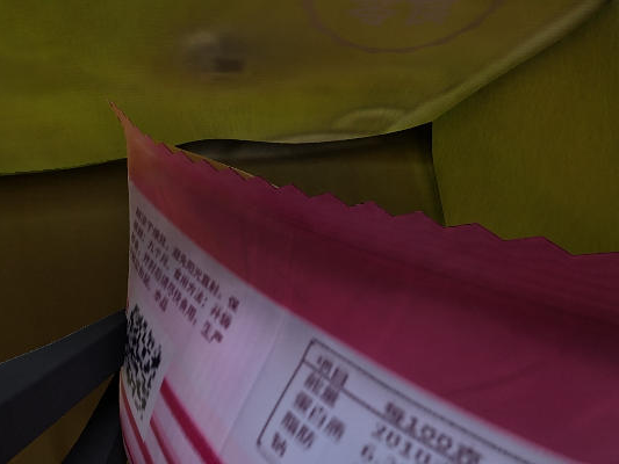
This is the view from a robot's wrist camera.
The camera depth at pixel (250,28) is 3 inches.
When pixel (271,31) and pixel (361,178) are compared by distance to the camera, the closer is pixel (271,31).
Of pixel (463,91) and pixel (220,407), the one nearer the lens is pixel (220,407).
The distance separating pixel (220,407) and pixel (250,28) is roughly 3 inches.
Looking through the camera, pixel (15,248) is about 6 inches away.
The depth of pixel (386,85) is 5 inches.
Straight-line distance, pixel (361,178) to pixel (271,31): 3 inches.
